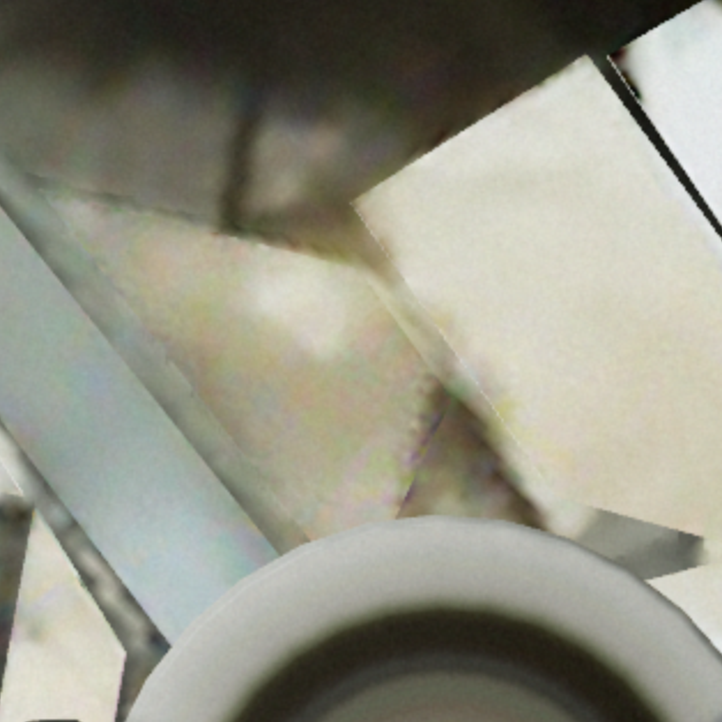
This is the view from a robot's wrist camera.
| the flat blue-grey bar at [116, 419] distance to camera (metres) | 0.202 |
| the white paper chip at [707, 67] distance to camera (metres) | 0.202 |
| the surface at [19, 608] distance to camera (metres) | 0.199 |
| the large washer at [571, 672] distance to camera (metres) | 0.109 |
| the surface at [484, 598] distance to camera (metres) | 0.109 |
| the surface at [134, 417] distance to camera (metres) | 0.202 |
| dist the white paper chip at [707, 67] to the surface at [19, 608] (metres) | 0.115 |
